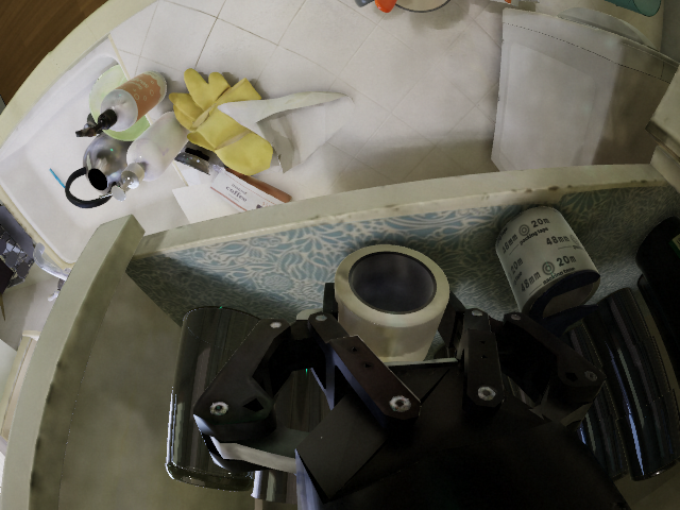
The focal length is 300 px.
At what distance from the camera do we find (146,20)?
0.295m

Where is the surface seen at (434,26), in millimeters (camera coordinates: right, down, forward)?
(142, -346, 338)

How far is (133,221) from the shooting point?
173mm

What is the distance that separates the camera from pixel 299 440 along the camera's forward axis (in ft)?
0.231

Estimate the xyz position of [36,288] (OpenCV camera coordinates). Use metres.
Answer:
(-1.319, 0.146, 0.796)

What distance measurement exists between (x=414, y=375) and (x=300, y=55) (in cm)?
45.7

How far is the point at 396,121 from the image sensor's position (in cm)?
46.6

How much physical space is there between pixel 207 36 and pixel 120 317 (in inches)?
16.56

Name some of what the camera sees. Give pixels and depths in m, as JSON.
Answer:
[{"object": "white soap dispenser", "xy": [145, 148], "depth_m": 0.347}, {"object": "soap bottle", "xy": [123, 98], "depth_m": 0.294}, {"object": "yellow rubber gloves", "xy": [208, 120], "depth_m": 0.409}, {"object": "paper towel", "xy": [290, 115], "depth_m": 0.451}]

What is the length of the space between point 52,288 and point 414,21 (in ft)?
4.466

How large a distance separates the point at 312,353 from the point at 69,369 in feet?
0.442

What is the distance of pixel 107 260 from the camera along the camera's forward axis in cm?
14.6

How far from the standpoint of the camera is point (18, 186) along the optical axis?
540mm

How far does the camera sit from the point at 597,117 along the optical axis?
0.196 metres

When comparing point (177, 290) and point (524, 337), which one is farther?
point (177, 290)

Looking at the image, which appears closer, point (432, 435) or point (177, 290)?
point (432, 435)

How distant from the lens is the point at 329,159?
524mm

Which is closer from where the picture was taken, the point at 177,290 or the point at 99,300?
the point at 99,300
